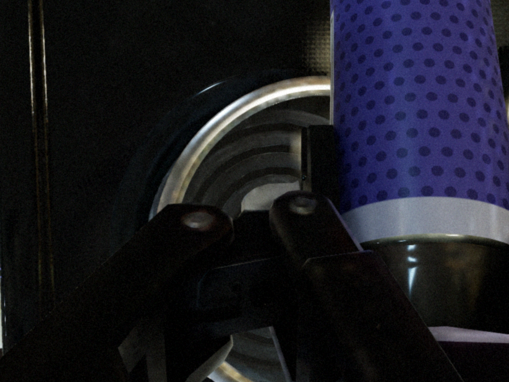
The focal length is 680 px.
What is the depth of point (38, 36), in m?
0.37
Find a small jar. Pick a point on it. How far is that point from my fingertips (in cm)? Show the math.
Where the fingertips would meet: at (416, 164), depth ≈ 17.0 cm
Small jar: at (428, 88), depth ≈ 15.2 cm
Ahead = object depth - fingertip depth = 15.2 - 17.0 = -1.8 cm
Right of the fingertips ≈ 0.0 cm
Down from the fingertips ≈ -1.8 cm
Distance = √(ahead² + right² + down²) = √((-1.8)² + 0.0² + (-1.8)²) = 2.5 cm
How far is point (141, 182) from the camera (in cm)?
37.0
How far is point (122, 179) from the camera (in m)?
0.37
